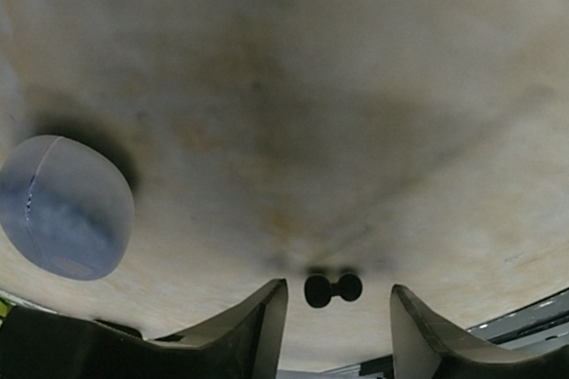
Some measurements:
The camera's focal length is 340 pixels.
Q1. With 5 cm more along my pointing direction, would I still be short of point (x=38, y=287)?
A1. No

Q2. Is point (x=317, y=319) positioned to the left or right of the gripper in this frame? Tell me briefly.
A2. Left, I think.

Q3. By how much should the gripper move forward to bring its tips level with point (x=317, y=319) (cm)? Tell me briefly.
A3. Something like 3.2 cm.

Q4. How far does the camera sit from point (x=74, y=313) (cm)? Tell me briefly.
A4. It's about 30.4 cm away.

Q5. Identify whether point (x=74, y=313) is left or right of the gripper in the image. Tell me briefly.
A5. For point (x=74, y=313), it's left.

Q6. On which side, left or right, of the fingers is point (x=38, y=287)? Tell me briefly.
A6. Left, no doubt.

